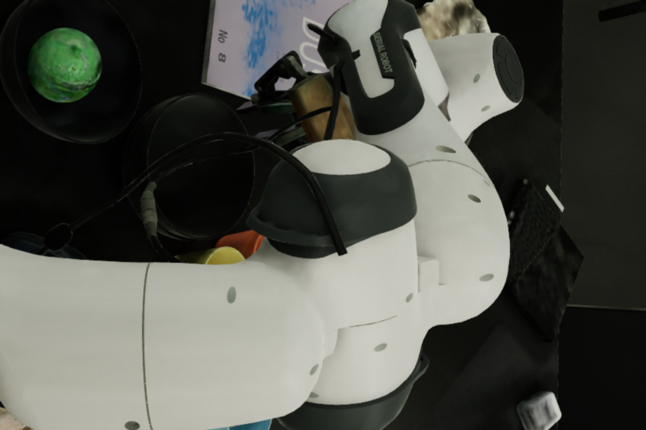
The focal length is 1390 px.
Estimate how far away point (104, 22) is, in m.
1.527
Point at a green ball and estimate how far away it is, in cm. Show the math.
Location: (57, 72)
Opposite edges: (37, 92), (91, 38)
Apparent size = √((91 - 37)² + (92 - 38)²) = 76 px
Physical size ≈ 8.0 cm
Distance = focal length · physical size / apparent size = 1390 · 8.0 / 76 = 146.3 cm
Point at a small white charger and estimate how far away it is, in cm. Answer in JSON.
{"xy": [540, 410], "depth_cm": 223.0}
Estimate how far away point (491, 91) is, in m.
1.335
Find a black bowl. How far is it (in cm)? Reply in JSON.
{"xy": [126, 181], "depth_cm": 155.5}
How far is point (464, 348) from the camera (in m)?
2.119
